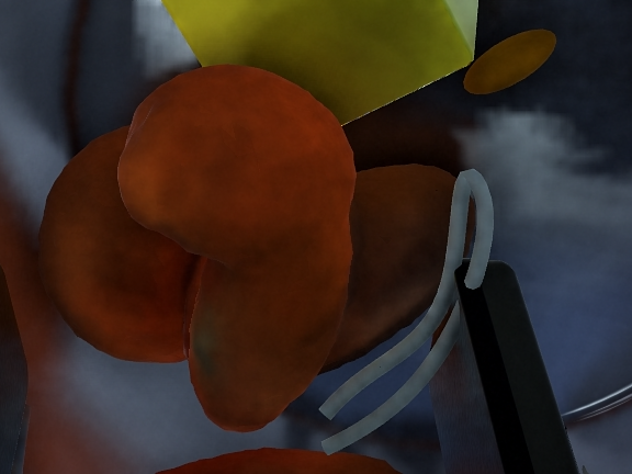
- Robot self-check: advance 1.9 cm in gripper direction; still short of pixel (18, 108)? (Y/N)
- Y
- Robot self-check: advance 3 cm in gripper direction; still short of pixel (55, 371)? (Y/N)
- N
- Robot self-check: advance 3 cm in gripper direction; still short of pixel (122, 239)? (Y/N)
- N
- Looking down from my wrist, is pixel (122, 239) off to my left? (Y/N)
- Y
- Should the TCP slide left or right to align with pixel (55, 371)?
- left
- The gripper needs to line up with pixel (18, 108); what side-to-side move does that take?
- left 1.3 in
